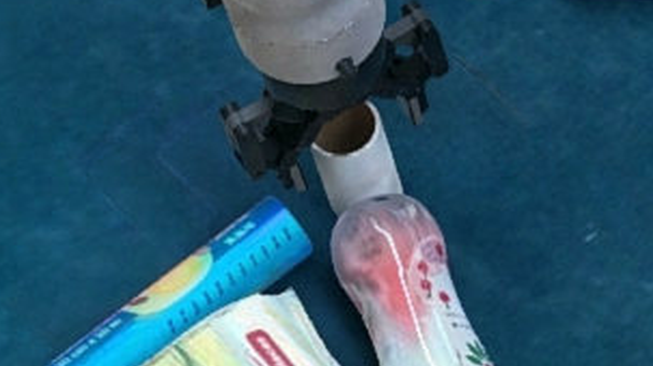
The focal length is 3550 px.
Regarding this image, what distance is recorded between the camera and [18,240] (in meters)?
2.28

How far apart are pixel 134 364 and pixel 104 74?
0.23 m

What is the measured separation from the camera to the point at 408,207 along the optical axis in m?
2.18

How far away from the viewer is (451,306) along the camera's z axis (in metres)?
2.16

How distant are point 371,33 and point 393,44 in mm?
87

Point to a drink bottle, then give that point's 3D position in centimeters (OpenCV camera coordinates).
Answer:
[397,293], at (4.3, 6.7, 215.5)

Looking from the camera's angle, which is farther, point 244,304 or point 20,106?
point 20,106

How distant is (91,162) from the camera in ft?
7.54

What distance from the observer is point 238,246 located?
2204 millimetres

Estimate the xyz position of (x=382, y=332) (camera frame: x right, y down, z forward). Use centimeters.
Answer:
(3.4, 9.1, 215.5)

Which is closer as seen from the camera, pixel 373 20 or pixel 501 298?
pixel 373 20

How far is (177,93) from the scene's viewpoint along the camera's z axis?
231.1 cm

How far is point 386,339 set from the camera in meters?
2.15

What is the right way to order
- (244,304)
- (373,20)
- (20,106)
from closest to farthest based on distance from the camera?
(373,20) → (244,304) → (20,106)

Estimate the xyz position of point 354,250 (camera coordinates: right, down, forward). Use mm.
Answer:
(17, 42, 2173)

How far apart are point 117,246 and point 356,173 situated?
0.595 ft

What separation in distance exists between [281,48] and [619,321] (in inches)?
12.87

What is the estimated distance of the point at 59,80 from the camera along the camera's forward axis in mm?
2329
